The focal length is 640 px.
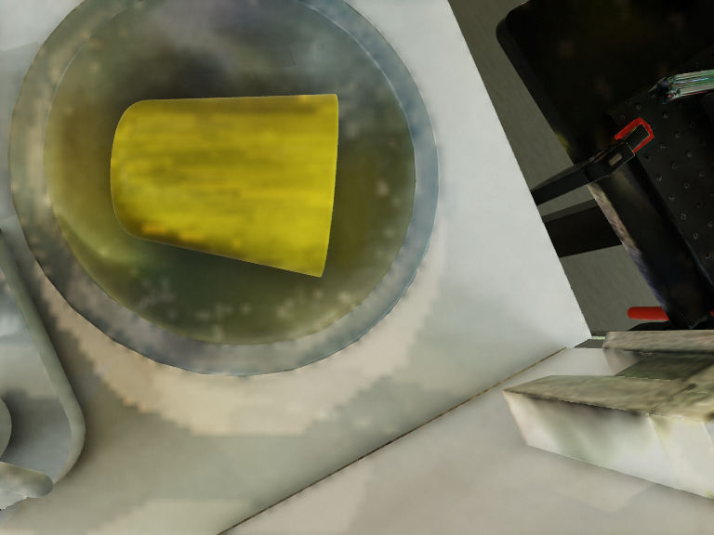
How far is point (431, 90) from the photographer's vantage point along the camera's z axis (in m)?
0.274

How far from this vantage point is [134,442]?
226mm

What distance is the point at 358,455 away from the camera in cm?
24.8

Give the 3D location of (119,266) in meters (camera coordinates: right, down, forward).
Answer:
(-0.098, -0.001, 0.263)

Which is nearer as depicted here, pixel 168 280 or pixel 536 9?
pixel 168 280

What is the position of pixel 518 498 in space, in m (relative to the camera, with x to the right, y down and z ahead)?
(0.041, 0.059, 0.162)

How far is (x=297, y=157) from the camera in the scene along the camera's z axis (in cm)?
23.5

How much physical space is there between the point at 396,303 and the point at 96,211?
13.1 centimetres

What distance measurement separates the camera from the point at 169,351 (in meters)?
0.231

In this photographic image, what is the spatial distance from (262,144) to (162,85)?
0.262 ft

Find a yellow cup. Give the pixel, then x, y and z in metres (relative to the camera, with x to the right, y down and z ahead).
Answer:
(223, 158), at (-0.049, -0.040, 0.235)

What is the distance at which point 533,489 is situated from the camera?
0.535 feet

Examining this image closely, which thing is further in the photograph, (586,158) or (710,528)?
(586,158)

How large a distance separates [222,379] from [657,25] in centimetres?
71.0

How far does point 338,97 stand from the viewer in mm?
295

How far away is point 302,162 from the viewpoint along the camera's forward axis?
9.23 inches

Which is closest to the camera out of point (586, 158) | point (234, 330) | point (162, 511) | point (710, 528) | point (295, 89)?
point (710, 528)

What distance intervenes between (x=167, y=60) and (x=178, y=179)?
0.074m
